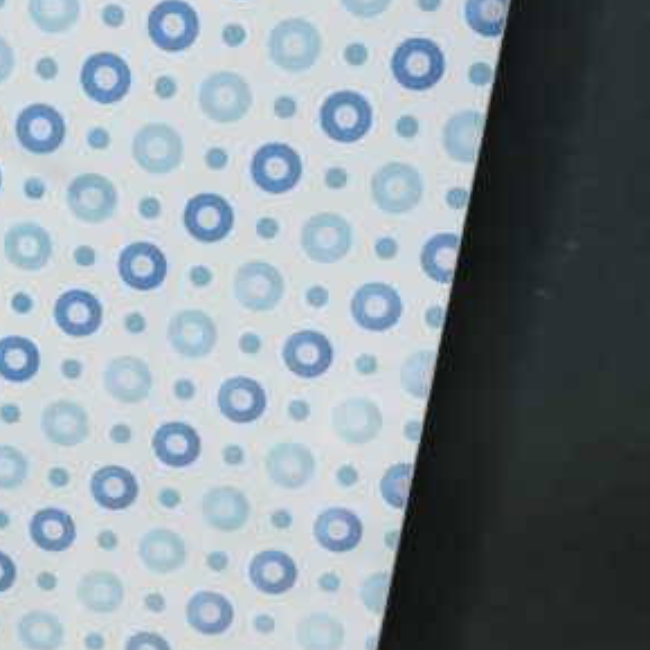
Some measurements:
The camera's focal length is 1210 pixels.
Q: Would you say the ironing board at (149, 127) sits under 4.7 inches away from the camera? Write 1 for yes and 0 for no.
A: 0
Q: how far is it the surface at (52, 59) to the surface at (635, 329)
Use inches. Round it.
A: 5 inches
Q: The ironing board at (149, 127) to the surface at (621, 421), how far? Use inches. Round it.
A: 5 inches
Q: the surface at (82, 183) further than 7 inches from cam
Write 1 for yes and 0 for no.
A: 1
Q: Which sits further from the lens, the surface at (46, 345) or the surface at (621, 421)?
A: The surface at (621, 421)
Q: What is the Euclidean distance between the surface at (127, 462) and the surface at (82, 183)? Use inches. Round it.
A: 2 inches
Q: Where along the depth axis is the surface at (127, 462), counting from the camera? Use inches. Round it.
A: 10 inches
